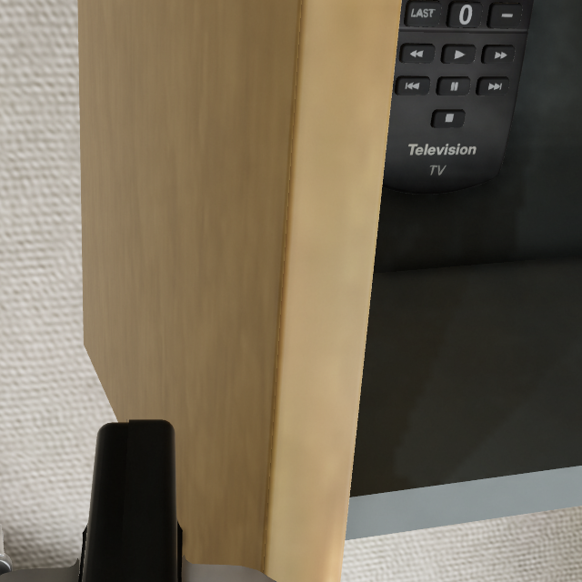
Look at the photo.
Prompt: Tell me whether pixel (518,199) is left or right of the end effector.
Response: For pixel (518,199), it's right.

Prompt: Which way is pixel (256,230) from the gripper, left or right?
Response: Right, that's it.

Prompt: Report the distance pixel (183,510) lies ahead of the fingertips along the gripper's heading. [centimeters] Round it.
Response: Estimated 8 cm.

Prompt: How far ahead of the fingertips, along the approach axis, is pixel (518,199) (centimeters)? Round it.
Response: Pixel (518,199) is 23 cm ahead.

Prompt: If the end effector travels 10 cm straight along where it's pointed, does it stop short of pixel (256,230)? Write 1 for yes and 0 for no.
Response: 0

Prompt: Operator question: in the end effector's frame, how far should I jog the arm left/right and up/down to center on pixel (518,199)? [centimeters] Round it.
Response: Move the gripper 13 cm to the right and 5 cm down.

